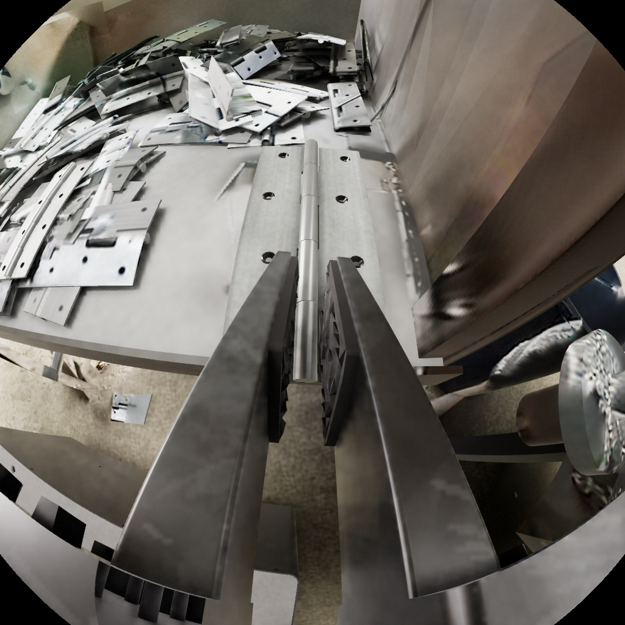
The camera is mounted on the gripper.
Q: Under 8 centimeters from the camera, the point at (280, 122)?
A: no
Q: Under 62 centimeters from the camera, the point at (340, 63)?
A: yes
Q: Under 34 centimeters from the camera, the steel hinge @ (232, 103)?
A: yes
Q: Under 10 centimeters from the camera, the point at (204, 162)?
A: no
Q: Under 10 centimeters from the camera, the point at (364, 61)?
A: no
